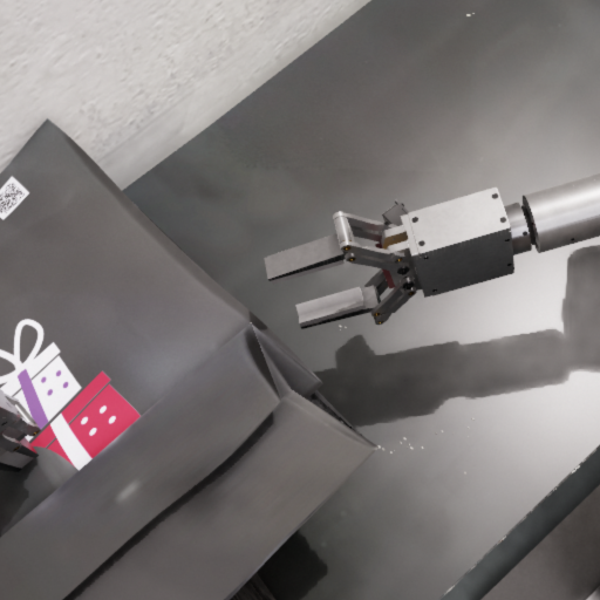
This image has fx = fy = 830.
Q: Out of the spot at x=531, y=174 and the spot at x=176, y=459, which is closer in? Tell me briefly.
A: I'd say the spot at x=176, y=459.
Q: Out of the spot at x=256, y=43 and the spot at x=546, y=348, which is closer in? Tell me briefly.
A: I'd say the spot at x=546, y=348.
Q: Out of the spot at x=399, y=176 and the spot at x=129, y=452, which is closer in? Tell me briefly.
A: I'd say the spot at x=129, y=452.
